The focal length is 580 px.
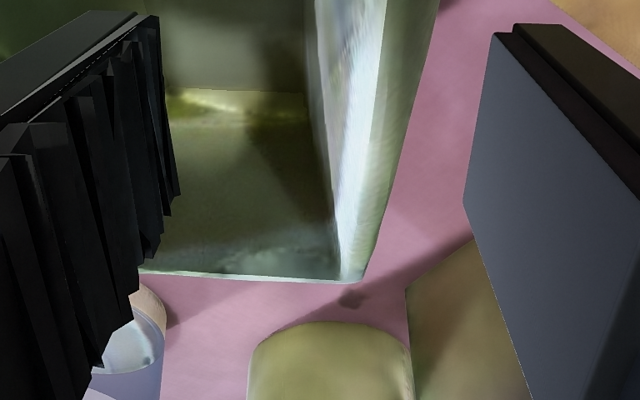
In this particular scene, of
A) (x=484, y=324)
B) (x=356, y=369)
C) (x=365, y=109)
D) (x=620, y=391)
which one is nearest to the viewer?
(x=620, y=391)

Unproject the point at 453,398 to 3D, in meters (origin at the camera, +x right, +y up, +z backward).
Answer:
(0.041, -0.060, -0.174)

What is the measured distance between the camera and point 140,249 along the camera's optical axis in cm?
7.4

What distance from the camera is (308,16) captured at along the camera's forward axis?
12.3 cm

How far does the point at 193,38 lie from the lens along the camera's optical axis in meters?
0.141

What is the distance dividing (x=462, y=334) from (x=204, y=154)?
0.102 meters

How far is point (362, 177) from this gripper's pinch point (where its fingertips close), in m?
0.011

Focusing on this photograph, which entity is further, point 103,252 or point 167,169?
point 167,169

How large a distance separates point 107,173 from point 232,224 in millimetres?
68

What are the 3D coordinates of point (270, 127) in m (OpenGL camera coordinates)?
(-0.013, 0.019, -0.146)

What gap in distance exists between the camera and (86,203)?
5.6 centimetres

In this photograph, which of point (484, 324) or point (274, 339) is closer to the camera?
point (484, 324)

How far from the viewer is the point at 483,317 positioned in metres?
0.181

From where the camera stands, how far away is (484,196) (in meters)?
0.078

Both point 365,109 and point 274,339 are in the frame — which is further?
point 274,339

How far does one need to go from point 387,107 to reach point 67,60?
0.039m

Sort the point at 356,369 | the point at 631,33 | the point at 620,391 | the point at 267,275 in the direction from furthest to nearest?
the point at 356,369 → the point at 631,33 → the point at 267,275 → the point at 620,391

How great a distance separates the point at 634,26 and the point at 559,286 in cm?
12.7

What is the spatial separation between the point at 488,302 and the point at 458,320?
1.3 cm

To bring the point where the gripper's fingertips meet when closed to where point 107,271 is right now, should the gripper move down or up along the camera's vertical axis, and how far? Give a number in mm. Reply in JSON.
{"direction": "down", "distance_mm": 19}

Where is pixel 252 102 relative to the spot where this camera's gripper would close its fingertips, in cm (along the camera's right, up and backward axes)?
(-1.8, 1.4, -6.7)

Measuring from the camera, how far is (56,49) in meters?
0.062

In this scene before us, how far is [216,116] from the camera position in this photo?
0.148 m

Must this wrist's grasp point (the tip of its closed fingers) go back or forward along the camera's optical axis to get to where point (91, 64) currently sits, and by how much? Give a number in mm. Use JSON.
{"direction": "back", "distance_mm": 25}

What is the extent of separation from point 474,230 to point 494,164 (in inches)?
0.49

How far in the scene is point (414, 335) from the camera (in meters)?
0.208

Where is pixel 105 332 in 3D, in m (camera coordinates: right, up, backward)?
(-0.023, -0.014, -0.063)
